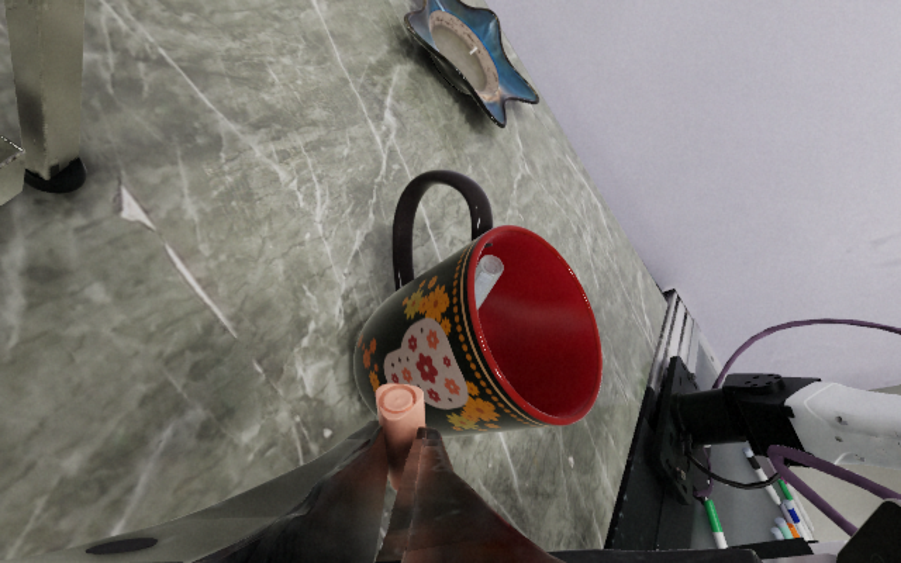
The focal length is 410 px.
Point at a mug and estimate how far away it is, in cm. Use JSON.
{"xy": [558, 377], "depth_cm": 24.8}
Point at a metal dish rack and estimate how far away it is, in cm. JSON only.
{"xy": [52, 87], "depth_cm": 15.3}
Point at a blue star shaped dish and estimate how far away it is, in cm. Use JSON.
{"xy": [445, 30], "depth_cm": 50.0}
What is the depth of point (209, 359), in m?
0.218
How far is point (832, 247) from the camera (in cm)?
62.2
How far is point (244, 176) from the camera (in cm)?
26.9
